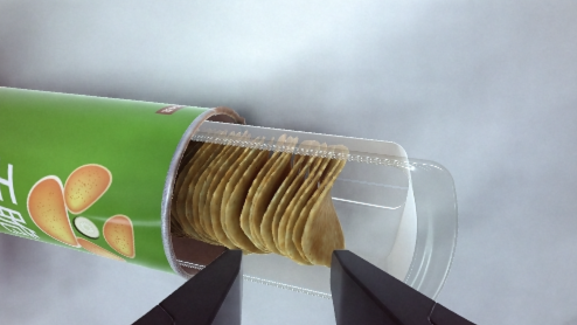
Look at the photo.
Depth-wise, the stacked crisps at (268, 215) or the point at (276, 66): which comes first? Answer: the stacked crisps at (268, 215)
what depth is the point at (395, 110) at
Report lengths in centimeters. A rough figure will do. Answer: 18 cm
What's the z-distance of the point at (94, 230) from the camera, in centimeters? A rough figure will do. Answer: 14 cm
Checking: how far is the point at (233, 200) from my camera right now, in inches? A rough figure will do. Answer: 6 in
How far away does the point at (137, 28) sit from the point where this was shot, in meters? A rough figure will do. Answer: 0.20 m
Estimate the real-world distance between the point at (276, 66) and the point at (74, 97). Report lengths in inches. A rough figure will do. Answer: 3 in
